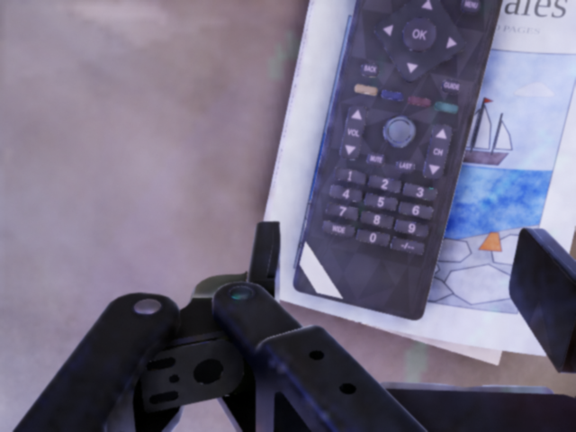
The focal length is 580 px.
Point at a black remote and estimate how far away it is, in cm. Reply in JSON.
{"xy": [368, 230], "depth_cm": 23.3}
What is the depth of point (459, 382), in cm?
30.7
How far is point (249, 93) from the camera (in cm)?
26.5
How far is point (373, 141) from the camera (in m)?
0.231
